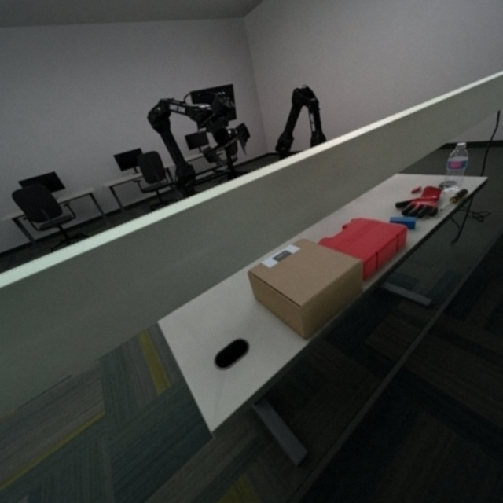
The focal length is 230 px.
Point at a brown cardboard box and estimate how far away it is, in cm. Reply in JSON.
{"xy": [280, 281], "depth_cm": 60.5}
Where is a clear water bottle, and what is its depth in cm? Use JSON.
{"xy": [454, 185], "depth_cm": 101.2}
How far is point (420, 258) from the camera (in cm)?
179.6
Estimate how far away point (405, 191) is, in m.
1.156
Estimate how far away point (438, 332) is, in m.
1.267
